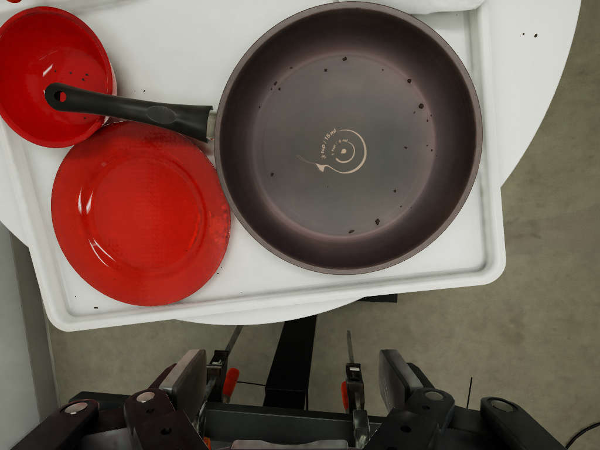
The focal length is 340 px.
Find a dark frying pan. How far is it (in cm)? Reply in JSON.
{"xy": [332, 154], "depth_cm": 44.9}
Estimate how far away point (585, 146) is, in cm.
108.0
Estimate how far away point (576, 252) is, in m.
1.14
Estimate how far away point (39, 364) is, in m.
1.32
